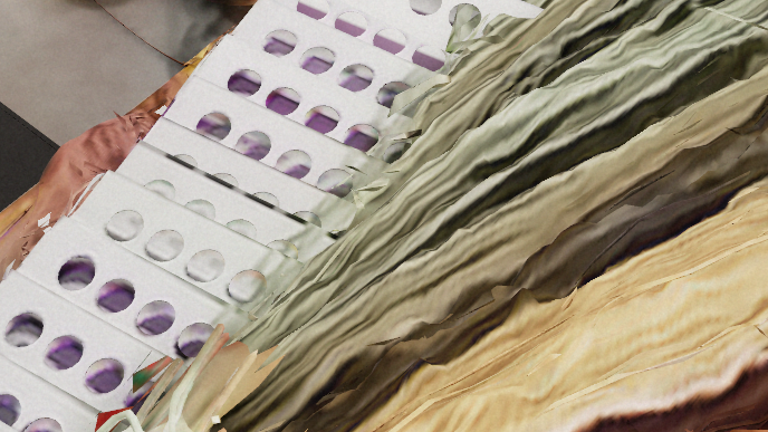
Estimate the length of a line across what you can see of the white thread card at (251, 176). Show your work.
Physical span: about 6.5 cm
Opposite edges: (150, 130), (351, 222)
Apparent span = sqrt((351 - 150)^2 + (222 - 130)^2) = 221 px
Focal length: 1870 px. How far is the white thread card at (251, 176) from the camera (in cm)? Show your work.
Distance from the camera = focal length * physical span / apparent span = 1870 * 6.5 / 221 = 55.0 cm
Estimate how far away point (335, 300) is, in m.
0.48
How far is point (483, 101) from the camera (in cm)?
53.4
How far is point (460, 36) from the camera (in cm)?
56.8
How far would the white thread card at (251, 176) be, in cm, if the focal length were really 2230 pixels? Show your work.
Distance from the camera = focal length * physical span / apparent span = 2230 * 6.5 / 221 = 65.6 cm
